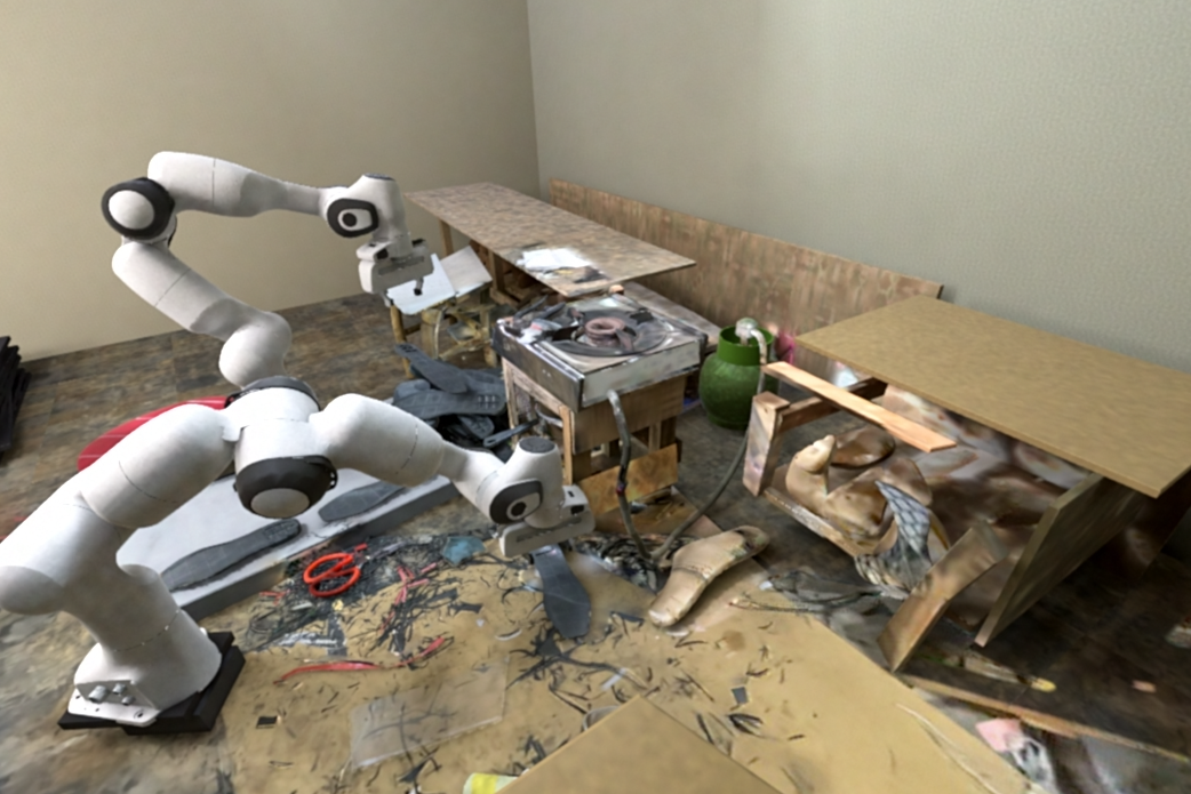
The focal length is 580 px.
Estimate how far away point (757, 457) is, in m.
1.23
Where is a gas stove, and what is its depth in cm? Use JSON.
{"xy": [629, 342], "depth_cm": 114.4}
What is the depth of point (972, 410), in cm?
97.8
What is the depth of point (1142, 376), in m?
1.06
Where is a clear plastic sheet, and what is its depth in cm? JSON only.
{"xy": [424, 710], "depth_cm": 102.5}
